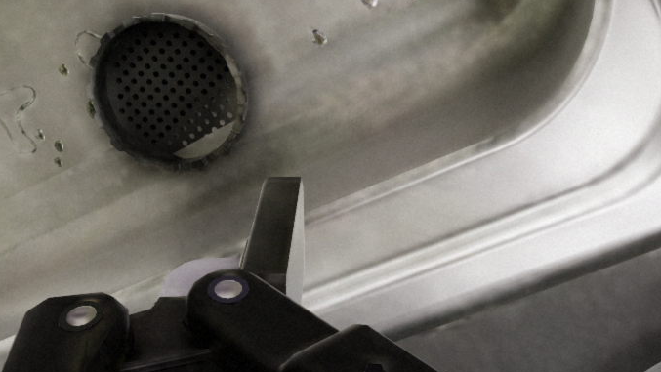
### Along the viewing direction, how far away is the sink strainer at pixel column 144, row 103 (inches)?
Looks like 15.3in.

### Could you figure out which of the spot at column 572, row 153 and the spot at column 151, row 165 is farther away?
I think the spot at column 151, row 165.

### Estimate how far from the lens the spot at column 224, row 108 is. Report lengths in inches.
Roughly 15.0in.

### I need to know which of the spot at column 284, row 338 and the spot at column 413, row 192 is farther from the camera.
the spot at column 413, row 192

